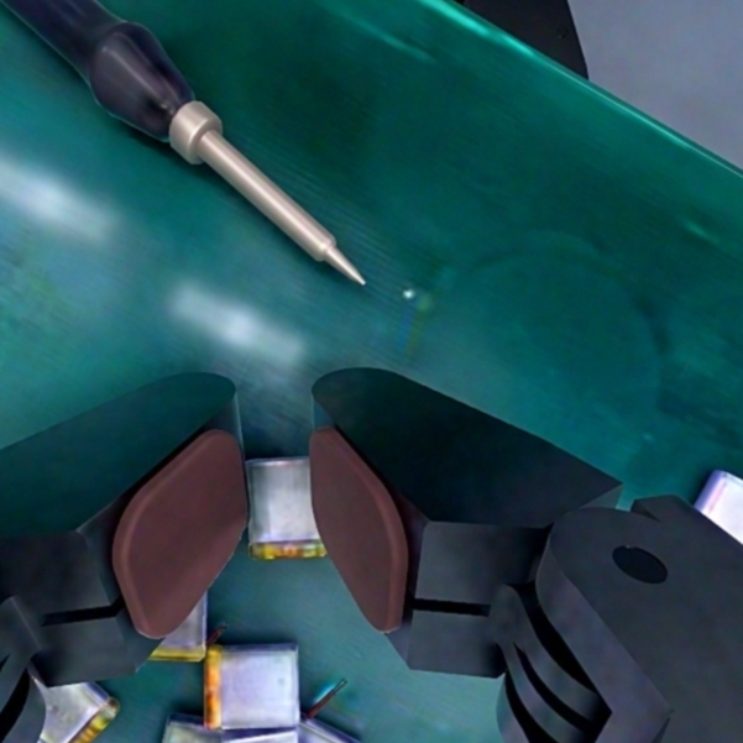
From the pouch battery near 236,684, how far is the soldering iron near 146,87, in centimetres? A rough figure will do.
~15 cm

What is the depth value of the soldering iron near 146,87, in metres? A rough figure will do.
~0.10 m

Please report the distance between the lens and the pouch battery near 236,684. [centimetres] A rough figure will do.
~12 cm

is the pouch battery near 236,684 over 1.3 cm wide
Yes

